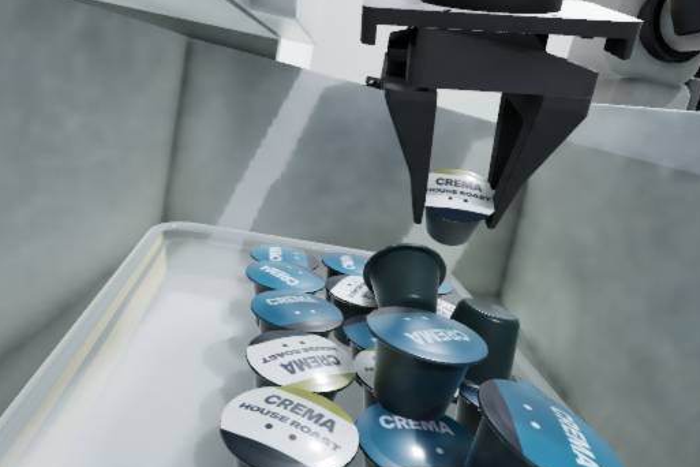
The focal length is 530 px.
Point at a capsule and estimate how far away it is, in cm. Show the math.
Position in the image: (448, 189)
Opposite edges: (456, 245), (461, 170)
Span in pixels = sqrt((461 - 456)^2 + (245 - 170)^2) = 75 px
Physical span ≈ 3.8 cm
Depth = focal length * physical span / span in pixels = 530 * 3.8 / 75 = 26.9 cm
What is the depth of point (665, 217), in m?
0.214
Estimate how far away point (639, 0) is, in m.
0.632
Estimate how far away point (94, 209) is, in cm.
26.3
